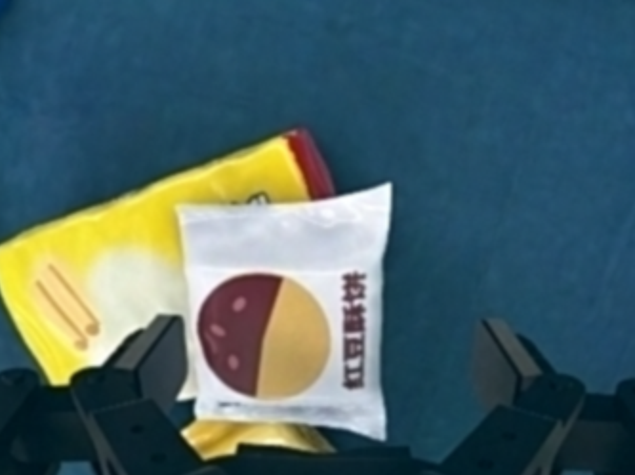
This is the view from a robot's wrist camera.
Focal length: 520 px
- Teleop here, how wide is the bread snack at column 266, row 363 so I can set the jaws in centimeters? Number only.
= 7.1
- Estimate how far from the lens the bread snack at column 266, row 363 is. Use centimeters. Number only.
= 18.4
